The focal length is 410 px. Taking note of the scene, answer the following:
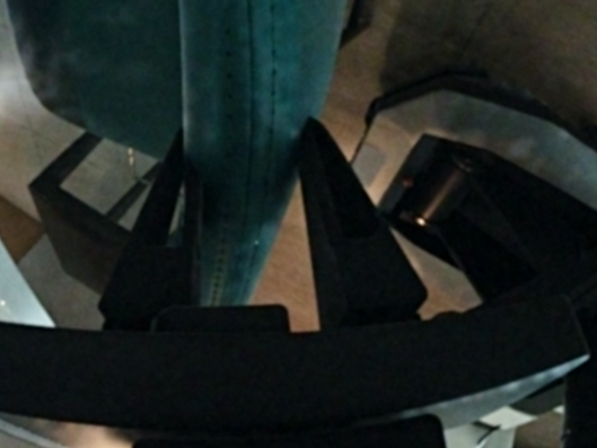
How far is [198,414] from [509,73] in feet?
3.21

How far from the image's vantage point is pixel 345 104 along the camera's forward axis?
1.03 meters

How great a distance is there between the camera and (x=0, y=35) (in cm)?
126.6

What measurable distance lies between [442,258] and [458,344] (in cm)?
94.0

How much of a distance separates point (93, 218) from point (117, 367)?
85.6 cm

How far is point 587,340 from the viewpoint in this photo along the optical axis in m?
0.25

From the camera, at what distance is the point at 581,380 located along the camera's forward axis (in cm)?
23.5

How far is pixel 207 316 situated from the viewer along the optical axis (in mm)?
61

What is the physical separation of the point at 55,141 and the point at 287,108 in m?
1.97

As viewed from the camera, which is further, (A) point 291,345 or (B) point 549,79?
(B) point 549,79

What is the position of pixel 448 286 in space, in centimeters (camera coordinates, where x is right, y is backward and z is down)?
(37.7, -97.9, 15.9)

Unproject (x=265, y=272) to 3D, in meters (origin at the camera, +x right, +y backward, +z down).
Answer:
(-0.137, -1.743, 0.208)

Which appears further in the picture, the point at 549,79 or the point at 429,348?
the point at 549,79

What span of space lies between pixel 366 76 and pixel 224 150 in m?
0.94

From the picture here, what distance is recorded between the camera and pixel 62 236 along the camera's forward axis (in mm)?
879

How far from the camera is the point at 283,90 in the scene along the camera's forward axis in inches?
3.42

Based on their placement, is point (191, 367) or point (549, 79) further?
point (549, 79)

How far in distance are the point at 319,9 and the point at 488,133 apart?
0.65 metres

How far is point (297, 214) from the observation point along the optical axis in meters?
1.41

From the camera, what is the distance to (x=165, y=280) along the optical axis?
0.07 m

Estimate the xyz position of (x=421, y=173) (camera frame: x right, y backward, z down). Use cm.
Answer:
(28.3, -90.7, -11.0)
